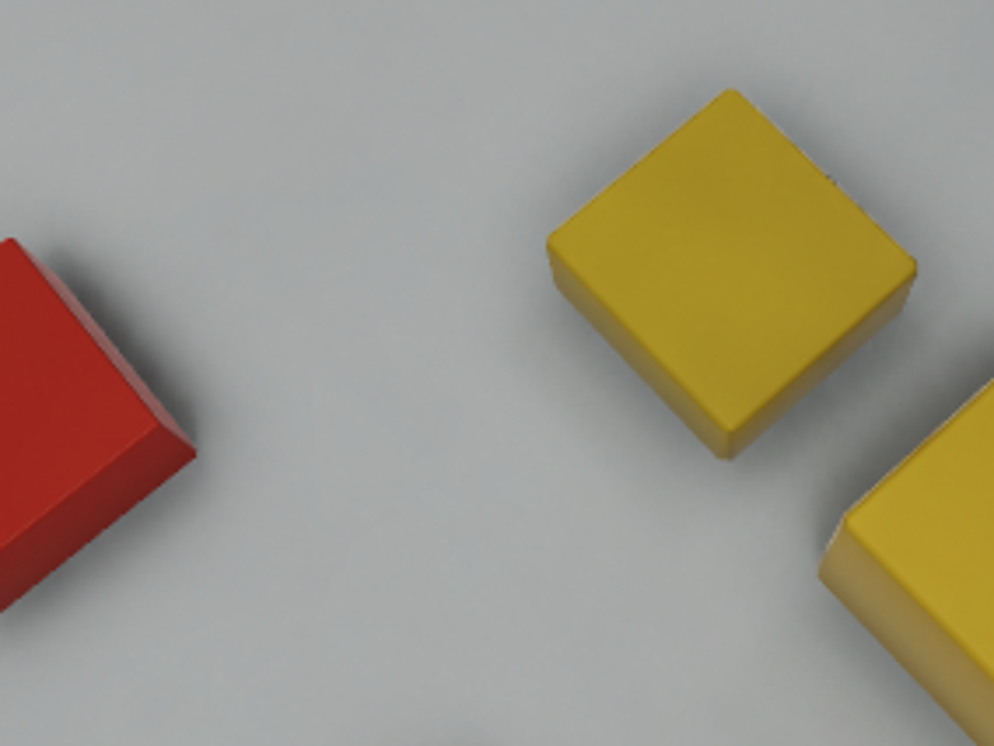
Relative to the camera, the yellow block @ (775,250) sits at a depth of 144 millimetres.
The actual distance between the yellow block @ (775,250) and the small red block @ (57,443) is close to 78 millimetres.
The physical width of the yellow block @ (775,250) comes out to 29 millimetres.
